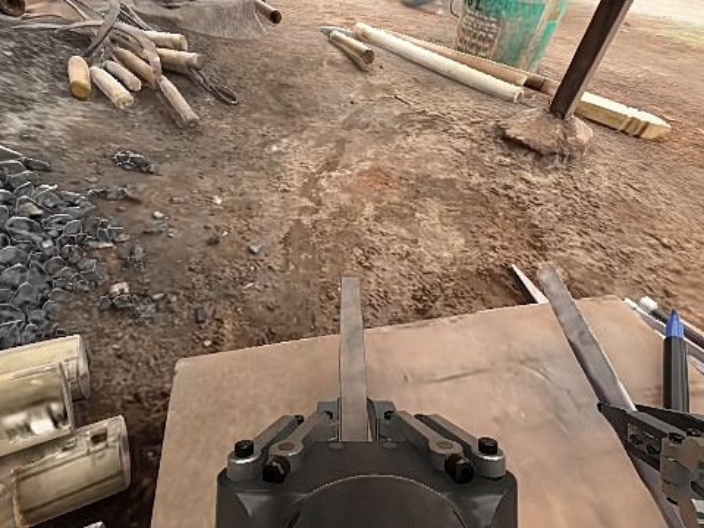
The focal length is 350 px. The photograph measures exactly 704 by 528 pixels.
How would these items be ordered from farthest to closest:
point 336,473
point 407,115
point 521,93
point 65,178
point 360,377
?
point 521,93, point 407,115, point 65,178, point 360,377, point 336,473

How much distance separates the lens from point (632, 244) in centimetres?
59.4

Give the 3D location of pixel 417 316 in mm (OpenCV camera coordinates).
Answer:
(91, 72, 485)

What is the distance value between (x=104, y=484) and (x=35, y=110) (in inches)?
26.85

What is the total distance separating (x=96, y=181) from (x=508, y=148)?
77.8 cm

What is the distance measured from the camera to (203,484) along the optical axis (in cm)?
21.0

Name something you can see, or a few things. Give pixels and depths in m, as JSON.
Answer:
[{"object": "grey bar", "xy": [351, 418], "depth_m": 0.203}, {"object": "pale wooden stake", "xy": [610, 116], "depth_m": 0.909}, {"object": "sickle", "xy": [195, 60], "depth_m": 0.781}, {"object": "pale cream pole", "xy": [374, 34], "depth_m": 1.290}]

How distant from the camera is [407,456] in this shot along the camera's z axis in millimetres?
122

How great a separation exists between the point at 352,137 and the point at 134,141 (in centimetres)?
43.7

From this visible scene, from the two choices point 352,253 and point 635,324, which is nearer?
point 635,324

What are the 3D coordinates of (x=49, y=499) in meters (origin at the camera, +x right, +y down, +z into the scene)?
(-0.233, 0.181, 0.269)

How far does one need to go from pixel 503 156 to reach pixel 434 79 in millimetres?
451

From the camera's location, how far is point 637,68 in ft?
4.549

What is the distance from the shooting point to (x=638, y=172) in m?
0.750

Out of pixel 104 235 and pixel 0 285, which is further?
pixel 104 235

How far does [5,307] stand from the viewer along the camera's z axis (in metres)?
0.394

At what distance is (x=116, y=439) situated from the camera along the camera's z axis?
0.299 m

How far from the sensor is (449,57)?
3.591 feet
